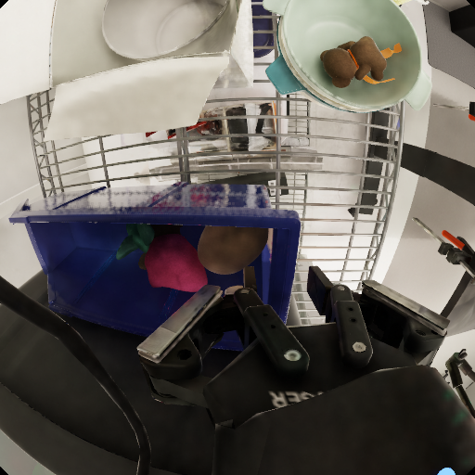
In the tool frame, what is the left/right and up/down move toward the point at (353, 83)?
7.7 centimetres to the right; 17.3 centimetres up
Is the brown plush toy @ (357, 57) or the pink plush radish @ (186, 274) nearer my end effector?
the pink plush radish
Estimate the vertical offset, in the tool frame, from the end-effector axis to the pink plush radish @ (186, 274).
2.3 centimetres down
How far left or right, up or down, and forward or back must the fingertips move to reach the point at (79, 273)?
26.1 centimetres to the left; 4.5 centimetres down; 8.7 centimetres forward
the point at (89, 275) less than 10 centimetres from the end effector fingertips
no
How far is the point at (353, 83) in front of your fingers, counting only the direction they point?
4.1 centimetres
